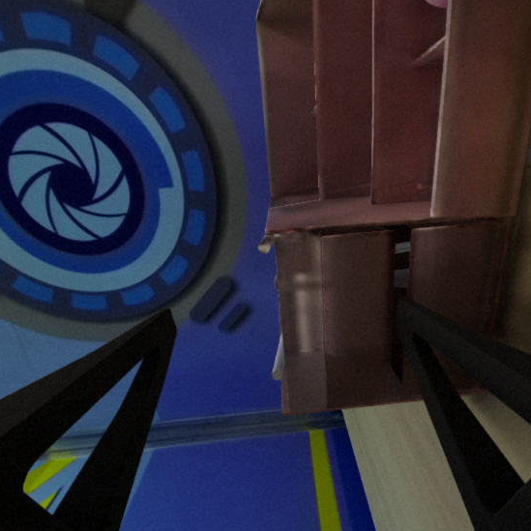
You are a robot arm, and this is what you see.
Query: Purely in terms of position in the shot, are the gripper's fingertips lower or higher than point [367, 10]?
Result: Lower.
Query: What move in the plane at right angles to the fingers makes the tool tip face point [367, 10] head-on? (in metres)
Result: Right 0.063 m; up 0.143 m.
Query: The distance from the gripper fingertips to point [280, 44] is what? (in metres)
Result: About 0.243 m.
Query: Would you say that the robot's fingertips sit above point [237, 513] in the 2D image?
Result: Yes.
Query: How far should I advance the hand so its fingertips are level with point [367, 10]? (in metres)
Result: About 0.146 m.
